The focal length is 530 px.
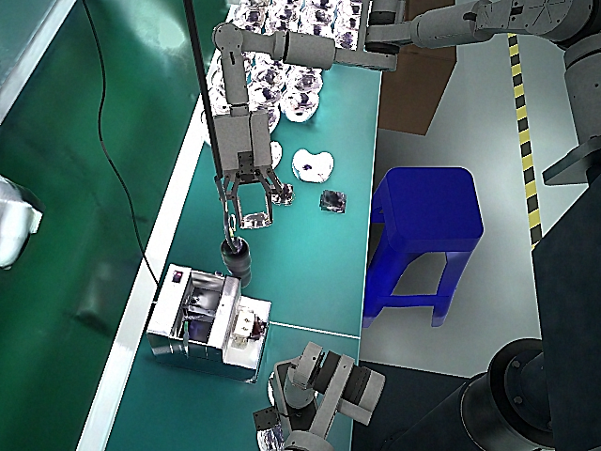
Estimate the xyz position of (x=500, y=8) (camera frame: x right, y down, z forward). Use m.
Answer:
(0.277, -0.299, 0.739)

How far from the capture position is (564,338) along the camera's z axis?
0.61 m

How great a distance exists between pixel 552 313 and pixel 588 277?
8.2cm

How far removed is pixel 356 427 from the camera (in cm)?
144.1

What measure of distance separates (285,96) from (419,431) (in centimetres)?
84.9

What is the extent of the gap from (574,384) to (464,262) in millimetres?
1085

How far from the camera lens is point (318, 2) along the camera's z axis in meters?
1.55

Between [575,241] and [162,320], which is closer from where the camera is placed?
[575,241]

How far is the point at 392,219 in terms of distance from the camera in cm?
157.0

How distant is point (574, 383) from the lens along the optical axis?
1.890ft

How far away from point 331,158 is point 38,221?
64.7cm

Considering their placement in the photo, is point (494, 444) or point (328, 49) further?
point (328, 49)

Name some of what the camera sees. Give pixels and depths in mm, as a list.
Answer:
- white rounded shell [302,111]: 1323 mm
- wired component [263,218]: 1009 mm
- screw feeder machine [190,294]: 967 mm
- black electric screwdriver [235,265]: 858 mm
- blue stool [441,206]: 1593 mm

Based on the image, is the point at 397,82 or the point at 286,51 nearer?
the point at 286,51

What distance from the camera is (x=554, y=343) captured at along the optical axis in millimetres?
631

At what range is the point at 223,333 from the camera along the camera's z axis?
0.87 meters

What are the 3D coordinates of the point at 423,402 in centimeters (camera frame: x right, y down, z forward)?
(34.5, 49.5, 149.3)

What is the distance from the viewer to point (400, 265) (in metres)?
1.63
